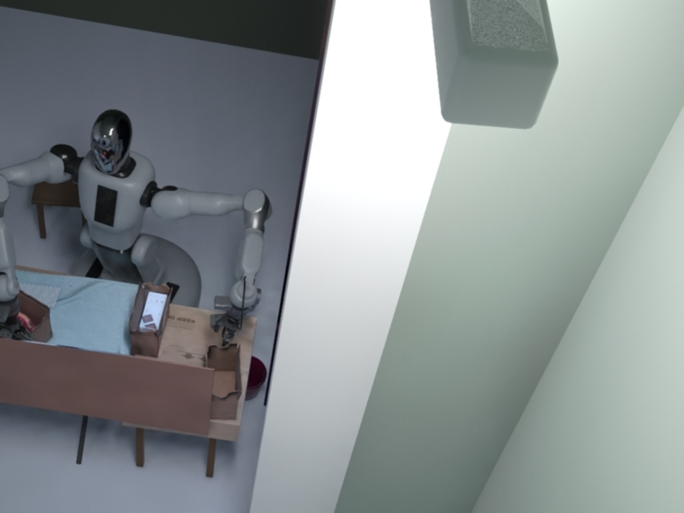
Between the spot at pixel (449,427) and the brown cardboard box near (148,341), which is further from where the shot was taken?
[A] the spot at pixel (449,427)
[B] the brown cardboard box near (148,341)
[B] the brown cardboard box near (148,341)
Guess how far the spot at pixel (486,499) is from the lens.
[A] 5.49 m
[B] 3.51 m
[B] 3.51 m
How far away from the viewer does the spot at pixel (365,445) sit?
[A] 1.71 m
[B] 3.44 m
[B] 3.44 m
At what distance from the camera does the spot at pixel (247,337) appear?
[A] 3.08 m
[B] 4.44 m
[B] 4.44 m
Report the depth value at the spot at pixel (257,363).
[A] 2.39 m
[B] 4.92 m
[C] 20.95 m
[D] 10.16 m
[B] 4.92 m
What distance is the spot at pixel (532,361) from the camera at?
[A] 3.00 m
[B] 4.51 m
[A] 3.00 m
